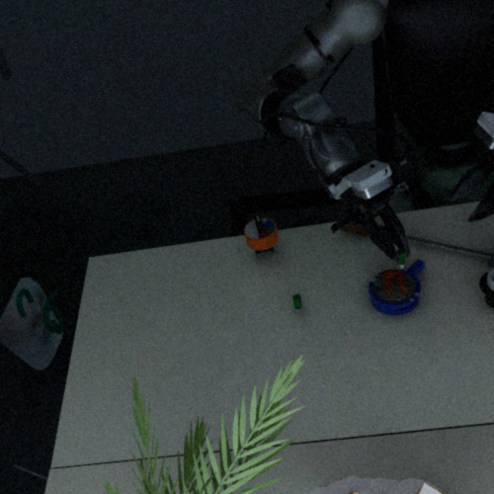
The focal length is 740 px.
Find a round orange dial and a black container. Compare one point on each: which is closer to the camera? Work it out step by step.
Round orange dial: pixel (257, 236), depth: about 109.8 cm
Black container: pixel (491, 297), depth: about 96.9 cm
Compare the depths: 96.9 < 109.8
Closer to the camera: black container
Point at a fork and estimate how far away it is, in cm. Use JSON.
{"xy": [472, 252], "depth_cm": 104.5}
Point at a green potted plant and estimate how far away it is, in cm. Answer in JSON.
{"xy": [272, 423], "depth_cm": 61.5}
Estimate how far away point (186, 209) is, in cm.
253.9
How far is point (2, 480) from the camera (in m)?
1.877
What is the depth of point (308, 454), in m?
0.875
